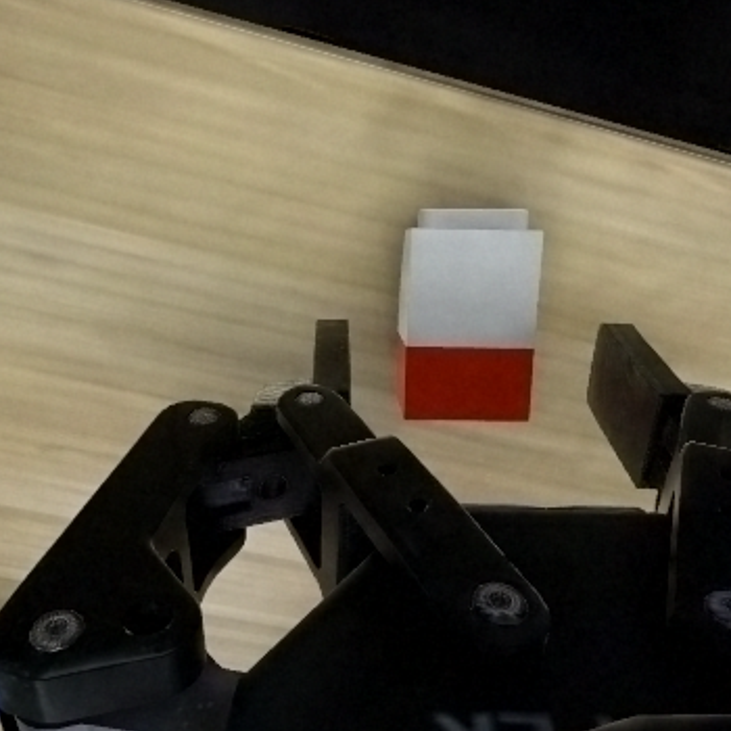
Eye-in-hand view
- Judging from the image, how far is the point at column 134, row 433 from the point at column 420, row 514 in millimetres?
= 159
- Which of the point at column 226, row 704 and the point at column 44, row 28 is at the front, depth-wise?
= point at column 226, row 704
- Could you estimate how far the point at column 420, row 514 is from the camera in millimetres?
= 87
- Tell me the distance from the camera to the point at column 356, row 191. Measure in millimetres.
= 189
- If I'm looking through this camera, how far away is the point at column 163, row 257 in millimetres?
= 197
